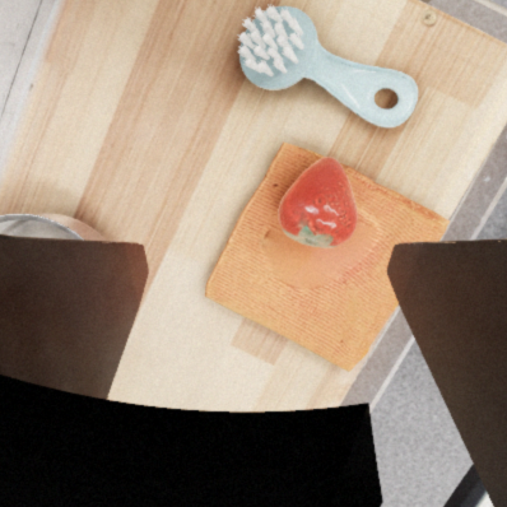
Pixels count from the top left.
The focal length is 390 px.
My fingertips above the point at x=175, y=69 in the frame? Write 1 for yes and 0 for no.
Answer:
0.
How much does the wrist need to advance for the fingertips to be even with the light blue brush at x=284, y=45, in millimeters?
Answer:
It's 114mm.
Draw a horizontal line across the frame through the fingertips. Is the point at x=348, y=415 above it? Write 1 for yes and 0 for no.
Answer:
0.
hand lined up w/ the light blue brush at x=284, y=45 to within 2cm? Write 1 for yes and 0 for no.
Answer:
0
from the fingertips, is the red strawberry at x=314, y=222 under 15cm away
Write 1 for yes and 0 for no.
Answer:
1
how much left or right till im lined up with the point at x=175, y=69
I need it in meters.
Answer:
Looks like 0.047m left.
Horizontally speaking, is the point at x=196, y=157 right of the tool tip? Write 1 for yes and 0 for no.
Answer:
0
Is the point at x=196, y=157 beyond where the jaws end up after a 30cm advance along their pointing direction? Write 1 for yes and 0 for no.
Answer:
0
